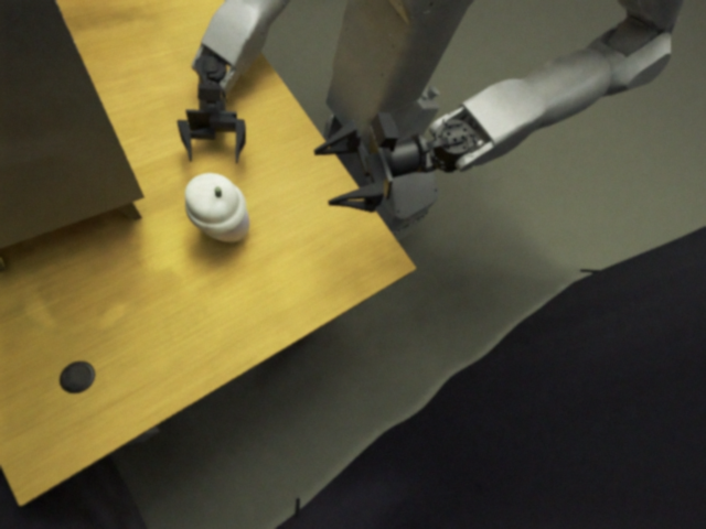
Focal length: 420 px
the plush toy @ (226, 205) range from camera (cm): 76
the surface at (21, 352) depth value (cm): 76
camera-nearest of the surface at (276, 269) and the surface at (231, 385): surface at (276, 269)
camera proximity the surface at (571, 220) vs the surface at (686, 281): surface at (686, 281)
